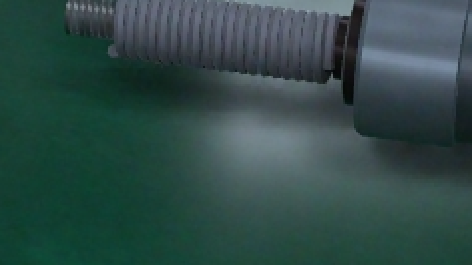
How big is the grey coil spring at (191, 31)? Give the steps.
Physical span ≈ 4.2 cm
Edge pixels: (113, 22), (334, 49)
Apparent span = √((334 − 113)² + (49 − 22)²) = 223 px
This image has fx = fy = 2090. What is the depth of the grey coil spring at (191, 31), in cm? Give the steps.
Distance from the camera = focal length × physical span ÷ apparent span = 2090 × 4.2 ÷ 223 = 39.4 cm
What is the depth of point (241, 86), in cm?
41.0
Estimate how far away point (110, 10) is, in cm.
40.0
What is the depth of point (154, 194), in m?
0.387
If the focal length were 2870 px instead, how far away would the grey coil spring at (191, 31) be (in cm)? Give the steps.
Distance from the camera = focal length × physical span ÷ apparent span = 2870 × 4.2 ÷ 223 = 54.1 cm
